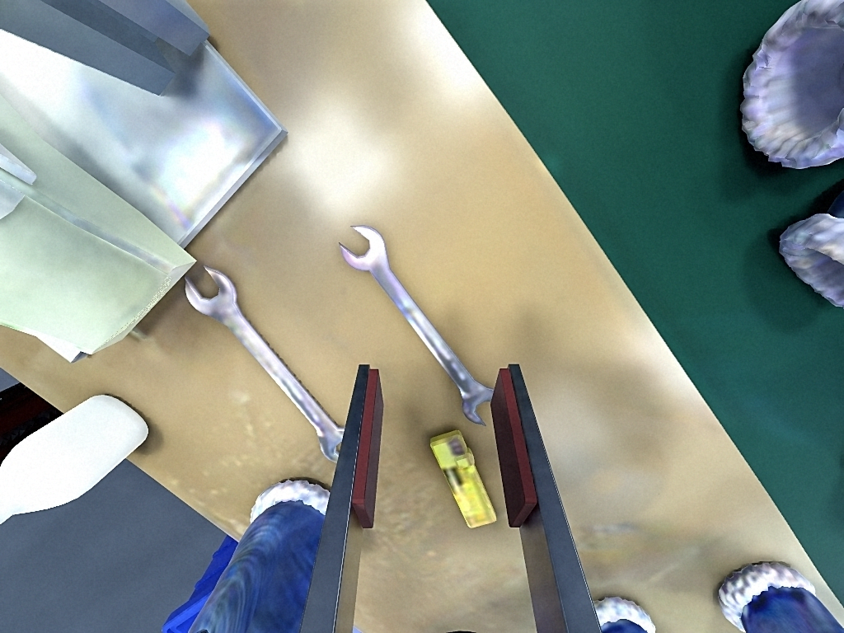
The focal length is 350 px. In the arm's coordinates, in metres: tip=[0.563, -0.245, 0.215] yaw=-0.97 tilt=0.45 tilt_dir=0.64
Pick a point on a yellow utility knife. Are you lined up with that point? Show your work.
Yellow utility knife: at (461, 487)
Going straight down, the gripper lands at: (434, 295)
Gap right in the image: about 0.024 m
Gap up in the image: about -0.153 m
Image right, in the arm's axes = (cos(yaw), sin(yaw)) = (cos(-0.97), sin(-0.97)) = (0.565, -0.825)
Image up, in the arm's axes = (-sin(yaw), cos(yaw)) = (0.825, 0.565)
Move = gap right * image right + gap up * image up = 0.024 * (0.565, -0.825) + (-0.153) * (0.825, 0.565) = (-0.113, -0.106) m
New position = tip + move = (0.563, -0.245) + (-0.113, -0.106) = (0.450, -0.351) m
Length of the move = sqrt((-0.113)^2 + (-0.106)^2) = 0.155 m
Lined up (within 0.02 m)? 0.155 >= 0.02, so no
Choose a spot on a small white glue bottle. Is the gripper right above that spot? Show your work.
Small white glue bottle: at (37, 472)
Going straight down, the gripper lands at: (434, 295)
Gap right in the image: about -0.232 m
Gap up in the image: about -0.089 m
Image right, in the arm's axes = (cos(yaw), sin(yaw)) = (cos(-0.97), sin(-0.97)) = (0.565, -0.825)
Image up, in the arm's axes = (-sin(yaw), cos(yaw)) = (0.825, 0.565)
Move = gap right * image right + gap up * image up = -0.232 * (0.565, -0.825) + (-0.089) * (0.825, 0.565) = (-0.205, 0.141) m
New position = tip + move = (0.563, -0.245) + (-0.205, 0.141) = (0.358, -0.104) m
Length of the move = sqrt((-0.205)^2 + 0.141^2) = 0.249 m
Lined up (within 0.02 m)? 0.249 >= 0.02, so no
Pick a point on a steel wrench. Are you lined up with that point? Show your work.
Steel wrench: at (223, 301)
Going straight down, the gripper lands at: (434, 295)
Gap right in the image: about -0.139 m
Gap up in the image: about -0.003 m
Image right, in the arm's axes = (cos(yaw), sin(yaw)) = (cos(-0.97), sin(-0.97)) = (0.565, -0.825)
Image up, in the arm's axes = (-sin(yaw), cos(yaw)) = (0.825, 0.565)
Move = gap right * image right + gap up * image up = -0.139 * (0.565, -0.825) + (-0.003) * (0.825, 0.565) = (-0.081, 0.113) m
New position = tip + move = (0.563, -0.245) + (-0.081, 0.113) = (0.482, -0.132) m
Length of the move = sqrt((-0.081)^2 + 0.113^2) = 0.139 m
Lined up (within 0.02 m)? 0.139 >= 0.02, so no
